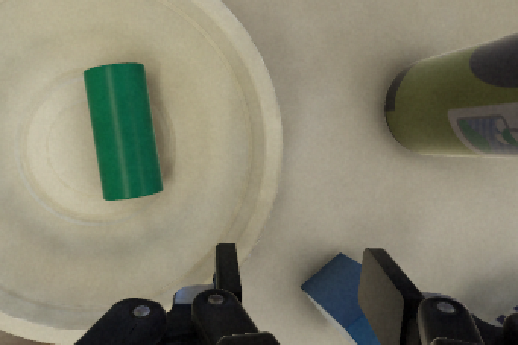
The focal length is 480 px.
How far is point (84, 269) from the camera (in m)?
0.224
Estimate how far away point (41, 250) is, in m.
0.228
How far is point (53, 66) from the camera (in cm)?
23.3
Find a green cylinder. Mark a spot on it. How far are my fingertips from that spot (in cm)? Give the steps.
Where the fingertips would meet: pixel (296, 267), depth: about 16.9 cm
Green cylinder: pixel (123, 151), depth: about 21.4 cm
Ahead = object depth - fingertip depth = 21.4 - 16.9 = 4.5 cm
Right of the fingertips: about -6.8 cm
Down from the fingertips: about -4.3 cm
Straight-line distance = sqrt(ahead^2 + right^2 + down^2) = sqrt(4.5^2 + (-6.8)^2 + (-4.3)^2) = 9.2 cm
